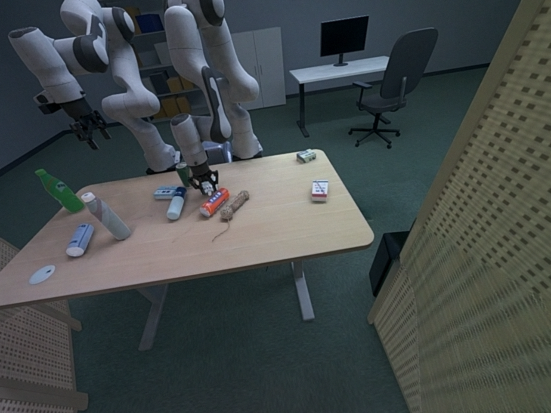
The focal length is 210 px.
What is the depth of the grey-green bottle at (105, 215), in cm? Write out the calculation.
Physical span ≈ 18.6 cm
Endpoints: (90, 200), (127, 236)
Apparent span = √((127 − 90)² + (236 − 200)²) = 52 px
Distance from the camera = focal length × physical span / apparent span = 210 × 18.6 / 52 = 75.1 cm
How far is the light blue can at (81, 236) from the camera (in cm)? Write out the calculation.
Physical span ≈ 13.5 cm
Endpoints: (72, 255), (88, 224)
Apparent span = √((88 − 72)² + (255 − 224)²) = 35 px
Distance from the camera = focal length × physical span / apparent span = 210 × 13.5 / 35 = 81.0 cm
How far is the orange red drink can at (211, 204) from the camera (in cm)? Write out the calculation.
Physical span ≈ 14.9 cm
Endpoints: (202, 213), (227, 189)
Apparent span = √((227 − 202)² + (213 − 189)²) = 35 px
Distance from the camera = focal length × physical span / apparent span = 210 × 14.9 / 35 = 89.4 cm
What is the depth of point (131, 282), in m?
0.683
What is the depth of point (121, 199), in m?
1.046
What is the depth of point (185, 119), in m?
0.738
